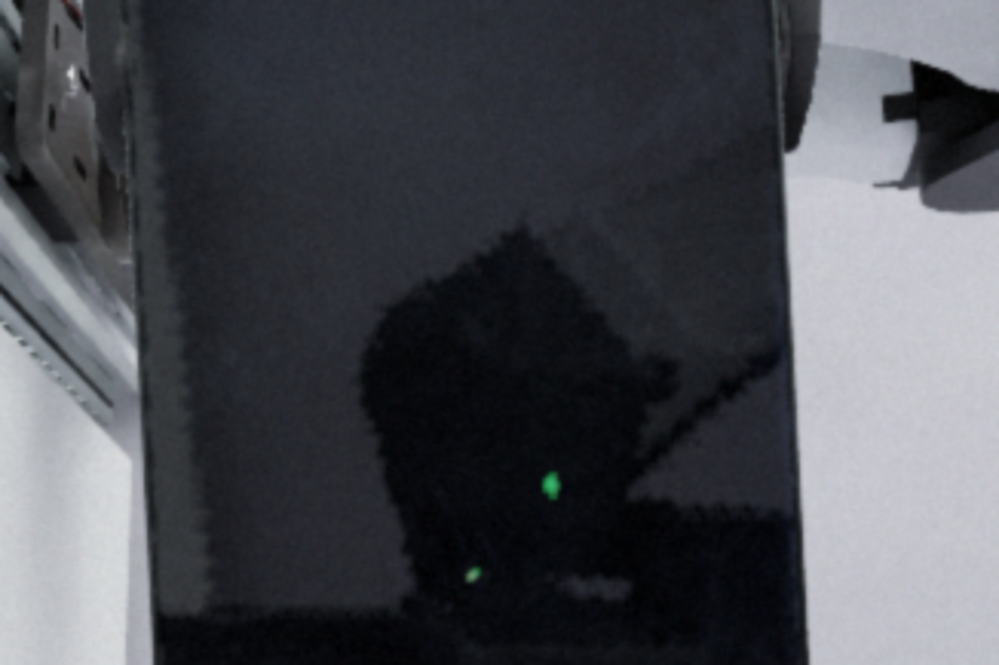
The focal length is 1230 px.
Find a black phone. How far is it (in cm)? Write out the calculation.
Pixel: (476, 145)
Edges: (147, 530), (802, 496)
Size in pixels = √((802 - 147)² + (530 - 496)²) = 656 px
Physical size ≈ 7.1 cm
Depth = focal length · physical size / size in pixels = 1230 · 7.1 / 656 = 13.3 cm
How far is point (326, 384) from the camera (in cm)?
13.3
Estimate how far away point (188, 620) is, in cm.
13.4
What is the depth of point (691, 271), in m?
0.131
